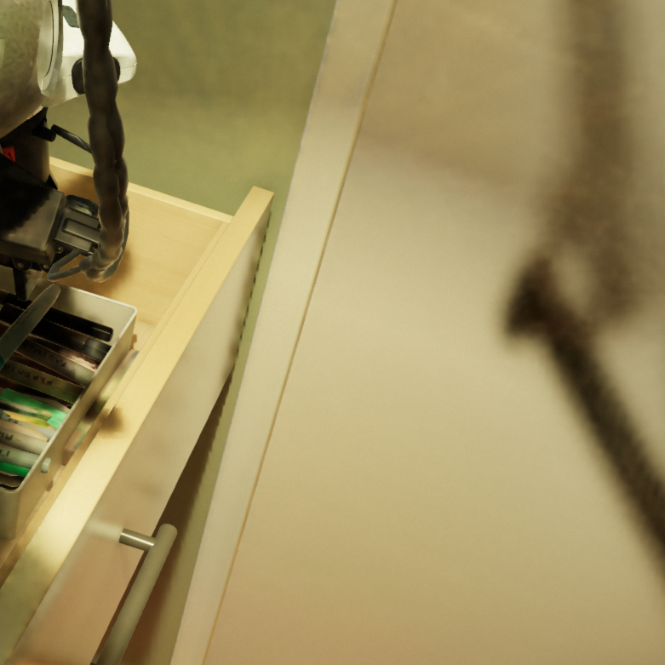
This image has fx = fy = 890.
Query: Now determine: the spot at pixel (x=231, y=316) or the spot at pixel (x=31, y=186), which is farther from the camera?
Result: The spot at pixel (x=231, y=316)
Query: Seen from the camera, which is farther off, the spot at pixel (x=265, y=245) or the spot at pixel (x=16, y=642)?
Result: The spot at pixel (x=265, y=245)
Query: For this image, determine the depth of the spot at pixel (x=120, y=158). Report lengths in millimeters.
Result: Around 306 millimetres
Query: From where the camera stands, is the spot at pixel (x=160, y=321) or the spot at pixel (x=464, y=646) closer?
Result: The spot at pixel (x=160, y=321)
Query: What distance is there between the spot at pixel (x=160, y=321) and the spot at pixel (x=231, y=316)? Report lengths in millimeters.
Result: Around 129 millimetres
